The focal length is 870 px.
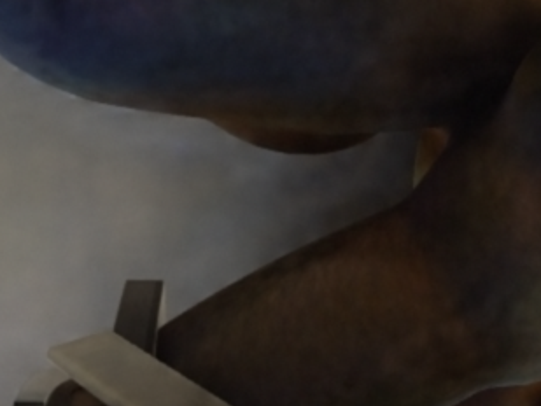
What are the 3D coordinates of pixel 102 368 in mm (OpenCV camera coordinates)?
(-20, 20, 102)

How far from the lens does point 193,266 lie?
17.5 cm

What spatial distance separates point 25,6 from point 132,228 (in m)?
0.07

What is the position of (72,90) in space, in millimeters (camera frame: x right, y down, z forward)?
(-28, -16, 120)

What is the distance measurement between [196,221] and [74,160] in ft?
0.09

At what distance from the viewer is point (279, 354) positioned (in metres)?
0.12

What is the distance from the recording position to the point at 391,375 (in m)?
0.12

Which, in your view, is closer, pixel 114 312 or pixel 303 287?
pixel 303 287

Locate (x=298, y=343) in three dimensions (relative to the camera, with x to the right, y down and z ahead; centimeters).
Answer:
(0.4, 2.0, 12.3)

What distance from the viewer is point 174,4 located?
111mm

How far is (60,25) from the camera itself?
4.34 inches

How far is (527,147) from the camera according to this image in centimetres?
11.9

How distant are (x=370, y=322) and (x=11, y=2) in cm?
6.4

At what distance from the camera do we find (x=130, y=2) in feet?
0.36

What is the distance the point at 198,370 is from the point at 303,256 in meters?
0.02

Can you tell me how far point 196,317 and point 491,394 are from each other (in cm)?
5.2

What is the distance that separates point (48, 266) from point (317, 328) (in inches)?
2.66

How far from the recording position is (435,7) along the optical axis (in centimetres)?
12.0

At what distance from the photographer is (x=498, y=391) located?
14.7cm
